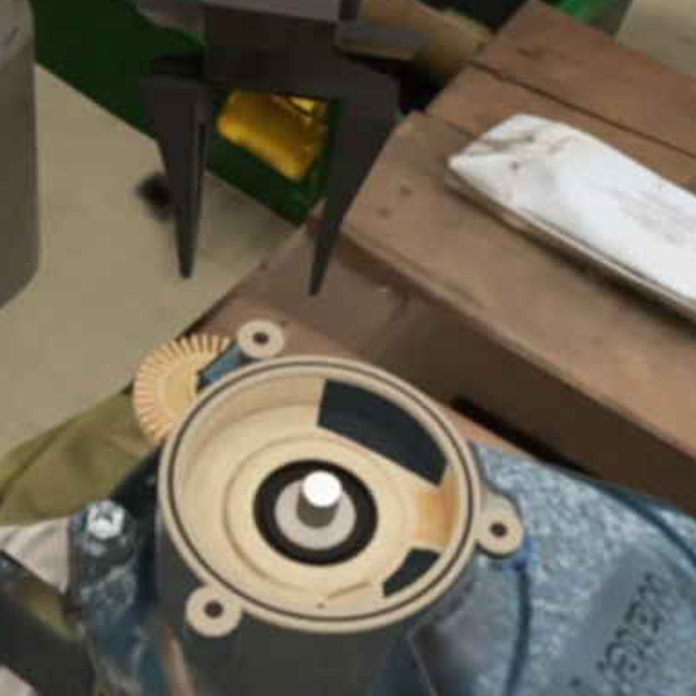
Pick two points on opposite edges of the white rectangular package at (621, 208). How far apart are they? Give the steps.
Actual span ~ 4.9 cm
Edge pixels: (594, 257), (644, 168)
Span in pixels = sqrt((644 - 594)**2 + (257 - 168)**2) = 102 px
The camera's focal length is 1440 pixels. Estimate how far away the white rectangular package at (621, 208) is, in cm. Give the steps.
Distance from the camera = focal length * actual span / span in pixels = 1440 * 4.9 / 102 = 69.2 cm
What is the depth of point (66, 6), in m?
1.02
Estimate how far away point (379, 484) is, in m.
0.36
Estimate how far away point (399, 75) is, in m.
1.06
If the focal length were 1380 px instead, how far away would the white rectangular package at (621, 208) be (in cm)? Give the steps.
Distance from the camera = focal length * actual span / span in pixels = 1380 * 4.9 / 102 = 66.3 cm
